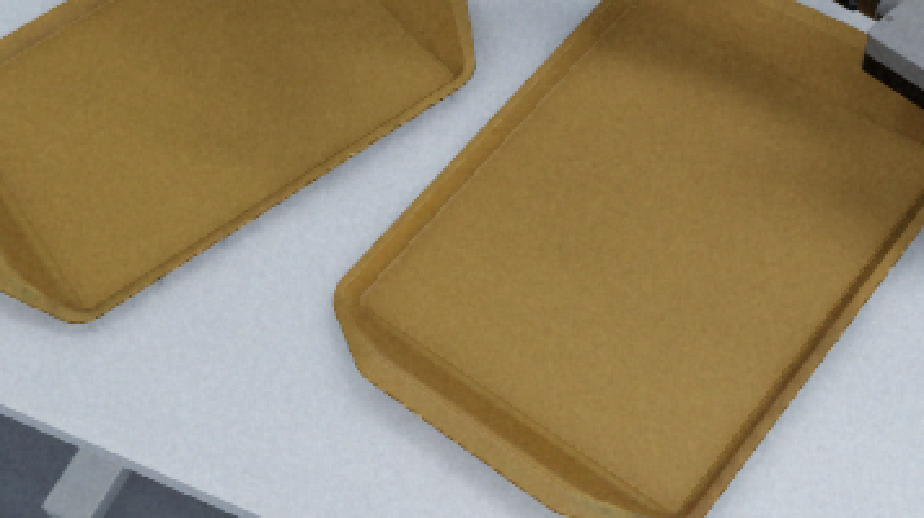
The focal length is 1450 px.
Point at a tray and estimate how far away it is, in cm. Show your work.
Pixel: (759, 180)
Opposite edges: (494, 115), (822, 362)
Size in pixels = √((822 − 494)² + (362 − 115)²) = 411 px
True size ≈ 31.2 cm
Depth = focal length × true size / size in pixels = 1450 × 31.2 / 411 = 110.1 cm
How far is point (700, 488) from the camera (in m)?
0.943
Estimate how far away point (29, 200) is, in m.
1.178
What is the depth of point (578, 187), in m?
1.096
